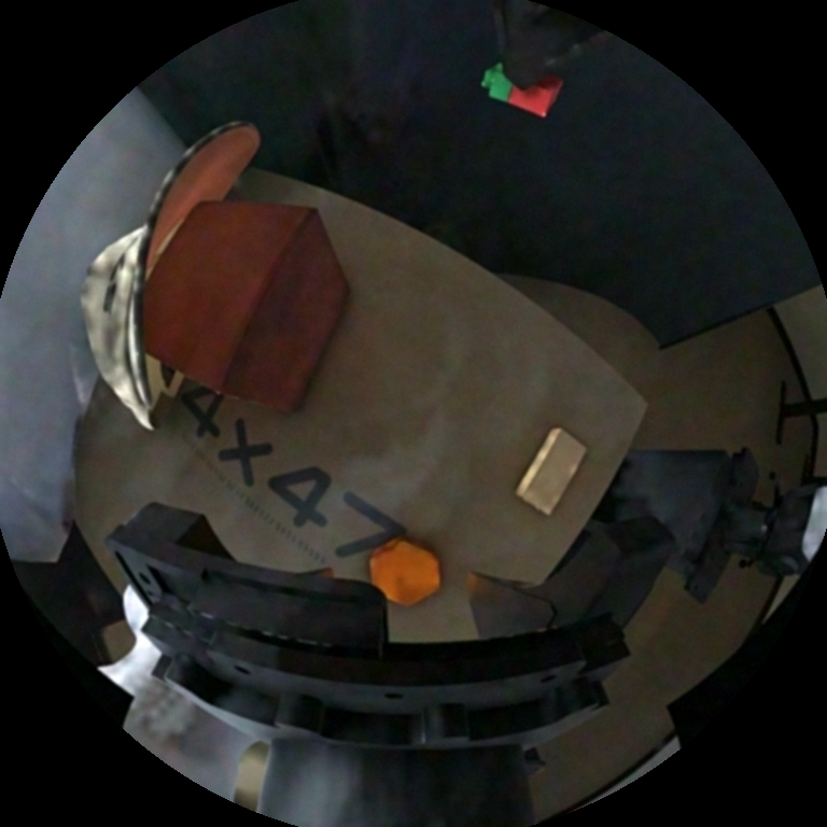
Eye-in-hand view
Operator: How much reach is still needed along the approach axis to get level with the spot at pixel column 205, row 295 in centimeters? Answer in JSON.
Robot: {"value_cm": 2.4}
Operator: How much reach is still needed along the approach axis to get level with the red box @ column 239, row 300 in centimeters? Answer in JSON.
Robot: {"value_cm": 2.1}
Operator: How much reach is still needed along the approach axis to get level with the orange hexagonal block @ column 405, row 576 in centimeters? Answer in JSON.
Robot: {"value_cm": 3.3}
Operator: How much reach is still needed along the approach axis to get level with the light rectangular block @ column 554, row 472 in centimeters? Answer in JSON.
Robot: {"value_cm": 6.1}
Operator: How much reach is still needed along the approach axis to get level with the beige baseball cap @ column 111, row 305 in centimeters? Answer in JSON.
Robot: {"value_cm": 1.6}
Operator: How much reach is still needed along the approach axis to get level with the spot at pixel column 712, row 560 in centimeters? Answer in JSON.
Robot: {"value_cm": 0.9}
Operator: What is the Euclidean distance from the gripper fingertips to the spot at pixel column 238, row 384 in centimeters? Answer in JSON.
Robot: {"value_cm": 13.1}
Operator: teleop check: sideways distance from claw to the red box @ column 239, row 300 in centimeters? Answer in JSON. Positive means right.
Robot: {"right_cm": -7.5}
